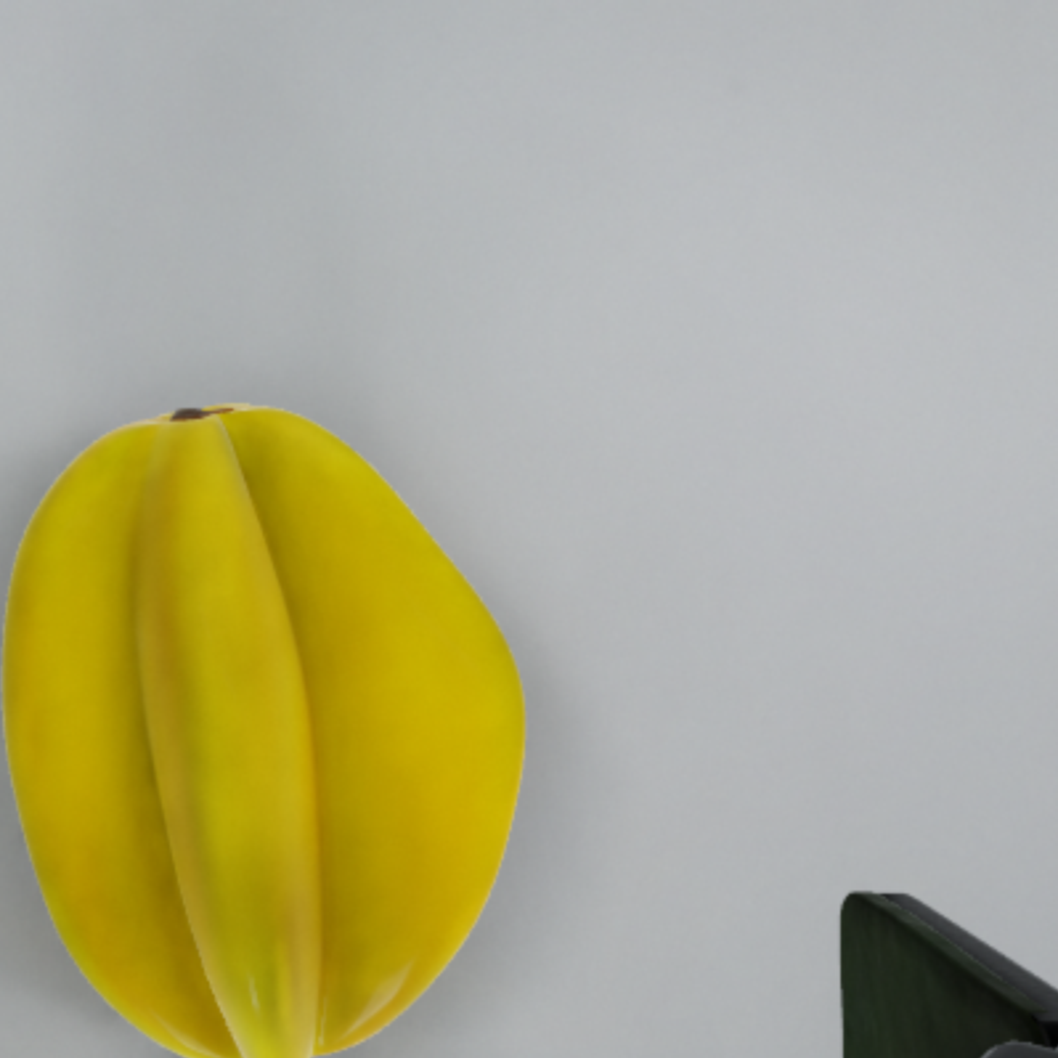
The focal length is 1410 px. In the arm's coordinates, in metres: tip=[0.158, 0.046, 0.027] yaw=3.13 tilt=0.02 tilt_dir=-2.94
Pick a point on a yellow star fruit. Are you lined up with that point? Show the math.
Yellow star fruit: pixel (269, 833)
Where the gripper would land: (382, 836)
Offset right in the image ~ -0.016 m
Offset up in the image ~ 0.005 m
Image right, in the arm's axes = (cos(yaw), sin(yaw)) = (cos(3.13), sin(3.13)) = (-1.000, 0.012)
Image up, in the arm's axes = (-sin(yaw), cos(yaw)) = (-0.012, -1.000)
Move = offset right * image right + offset up * image up = -0.016 * (-1.000, 0.012) + 0.005 * (-0.012, -1.000) = (0.016, -0.005) m
Target = tip + move = (0.158, 0.046) + (0.016, -0.005) = (0.174, 0.041) m
Distance to move = sqrt(0.016**2 + (-0.005)**2) = 0.017 m
Lined up (within 0.02 m)? 0.017 < 0.02, so yes
